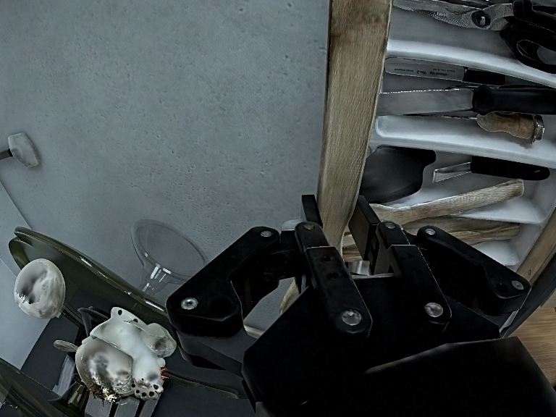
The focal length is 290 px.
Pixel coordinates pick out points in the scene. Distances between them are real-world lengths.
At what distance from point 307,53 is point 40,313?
265 mm

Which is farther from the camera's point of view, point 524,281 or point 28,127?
point 28,127

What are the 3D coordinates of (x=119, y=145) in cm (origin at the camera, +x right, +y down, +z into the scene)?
(-14.9, -5.9, 23.7)

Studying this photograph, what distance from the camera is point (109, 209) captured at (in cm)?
31.1

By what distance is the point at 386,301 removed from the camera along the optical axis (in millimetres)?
83

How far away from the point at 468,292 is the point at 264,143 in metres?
0.16

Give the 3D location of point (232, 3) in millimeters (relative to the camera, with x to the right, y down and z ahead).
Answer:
(-27, -121, 138)

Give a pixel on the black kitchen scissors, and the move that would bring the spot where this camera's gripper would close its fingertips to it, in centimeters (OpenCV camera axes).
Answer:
(526, 11), offset (20.3, -18.7, -1.7)

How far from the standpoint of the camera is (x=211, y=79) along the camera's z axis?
17.6cm

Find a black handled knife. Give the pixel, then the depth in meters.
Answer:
[441, 103], 0.245 meters

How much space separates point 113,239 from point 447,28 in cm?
48.9

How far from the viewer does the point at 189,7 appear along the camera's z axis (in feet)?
0.47

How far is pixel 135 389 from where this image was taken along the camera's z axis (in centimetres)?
15.8

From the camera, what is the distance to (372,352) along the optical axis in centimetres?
6.6

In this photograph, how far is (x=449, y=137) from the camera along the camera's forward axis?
0.27 m

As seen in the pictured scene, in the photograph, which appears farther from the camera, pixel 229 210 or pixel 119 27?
pixel 229 210

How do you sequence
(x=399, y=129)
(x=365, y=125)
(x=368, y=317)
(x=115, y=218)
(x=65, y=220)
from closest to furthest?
(x=368, y=317) < (x=365, y=125) < (x=399, y=129) < (x=115, y=218) < (x=65, y=220)

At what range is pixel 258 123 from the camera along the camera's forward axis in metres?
0.19

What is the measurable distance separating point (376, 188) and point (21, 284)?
1.175 ft

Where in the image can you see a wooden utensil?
[444, 207]
